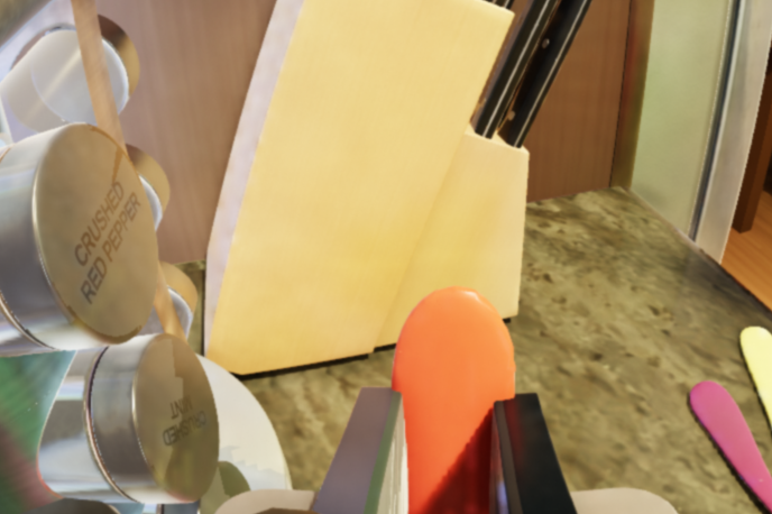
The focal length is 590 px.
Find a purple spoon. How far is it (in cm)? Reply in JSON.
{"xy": [728, 440], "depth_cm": 25.5}
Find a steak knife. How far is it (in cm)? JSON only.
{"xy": [532, 17], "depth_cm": 26.0}
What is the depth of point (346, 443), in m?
0.067
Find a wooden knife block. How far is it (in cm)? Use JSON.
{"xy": [349, 100], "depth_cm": 24.4}
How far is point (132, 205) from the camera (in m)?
0.111
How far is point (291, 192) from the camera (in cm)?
25.4
